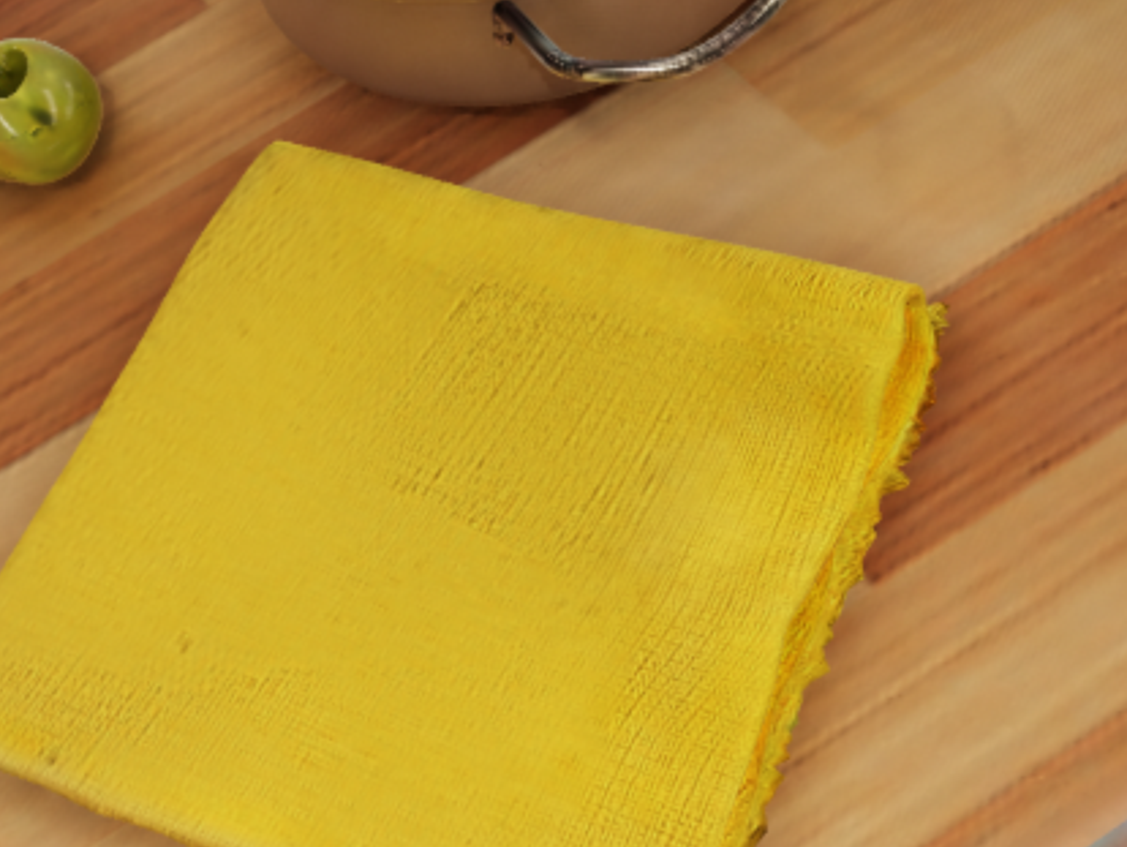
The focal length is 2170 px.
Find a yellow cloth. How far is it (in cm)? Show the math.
Pixel: (289, 608)
Edges: (109, 397), (829, 671)
Size in pixels = sqrt((829 - 109)^2 + (671 - 397)^2) = 770 px
Physical size ≈ 10.5 cm
Depth = focal length * physical size / size in pixels = 2170 * 10.5 / 770 = 29.6 cm
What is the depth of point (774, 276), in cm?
27.8
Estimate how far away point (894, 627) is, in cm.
25.9
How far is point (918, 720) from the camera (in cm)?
25.2
